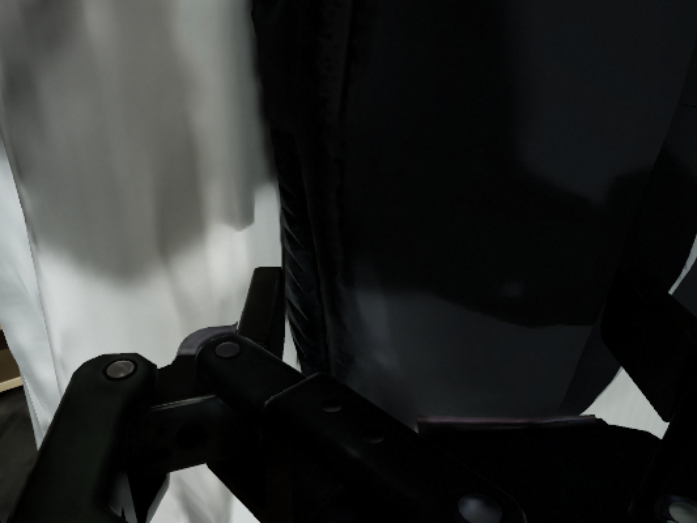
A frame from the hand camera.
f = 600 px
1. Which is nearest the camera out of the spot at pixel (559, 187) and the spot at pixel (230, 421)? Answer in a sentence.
Comparing the spot at pixel (559, 187) and the spot at pixel (230, 421), the smaller distance from the camera belongs to the spot at pixel (230, 421).
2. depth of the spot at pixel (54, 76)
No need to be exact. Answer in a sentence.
The spot at pixel (54, 76) is at a depth of 18 cm.
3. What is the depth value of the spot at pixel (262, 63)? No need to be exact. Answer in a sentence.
Along the camera's viewing axis, the spot at pixel (262, 63) is 17 cm out.
